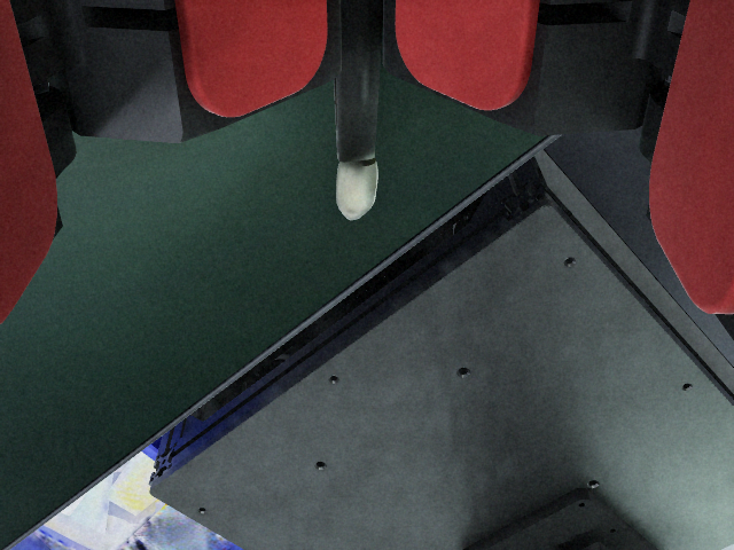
what is distance of pixel <338, 354> to the camera 69.2 centimeters
Given pixel <388, 83> and pixel <125, 389>, return the one closer to the camera. pixel <388, 83>
Hey, which is nearer the camera, pixel <493, 368> or pixel <139, 88>? pixel <139, 88>
Need depth of pixel <604, 478> from the camera. 79.6 centimeters
how far away is pixel <125, 389> from pixel <493, 368> 49.1 centimeters
How far is pixel <338, 354> to pixel <139, 88>? 58.7 centimeters
How far does pixel <17, 393> lie from the point of view of this shot? 25.9 centimeters
Kindly provide the distance between pixel <604, 478> and pixel <388, 83>. 69.8 centimeters
